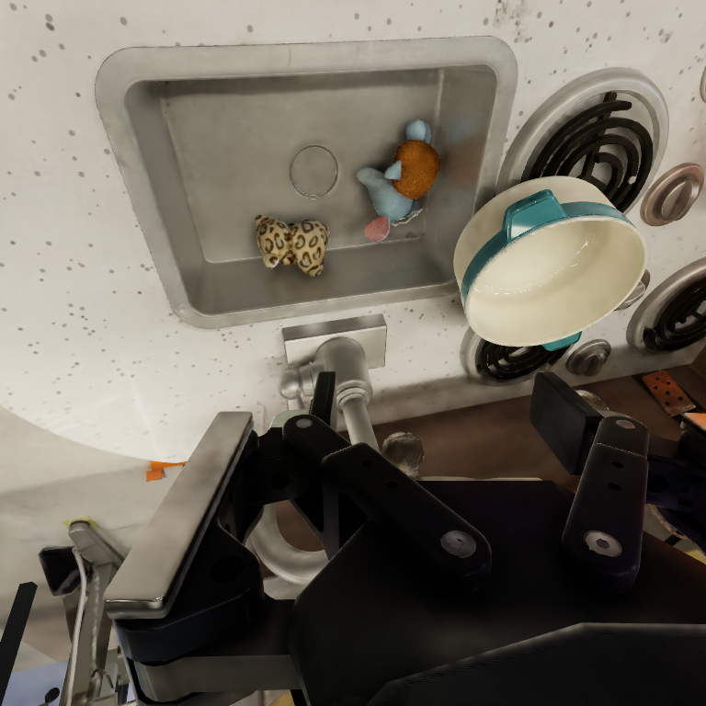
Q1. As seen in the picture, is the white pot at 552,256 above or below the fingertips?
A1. above

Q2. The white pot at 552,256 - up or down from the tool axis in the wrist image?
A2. up

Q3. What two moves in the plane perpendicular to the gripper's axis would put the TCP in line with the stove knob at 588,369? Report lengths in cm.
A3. 23.8 right / 11.9 down

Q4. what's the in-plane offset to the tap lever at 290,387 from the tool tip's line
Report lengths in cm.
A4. 8.3 left / 7.4 down

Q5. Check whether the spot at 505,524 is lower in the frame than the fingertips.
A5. yes

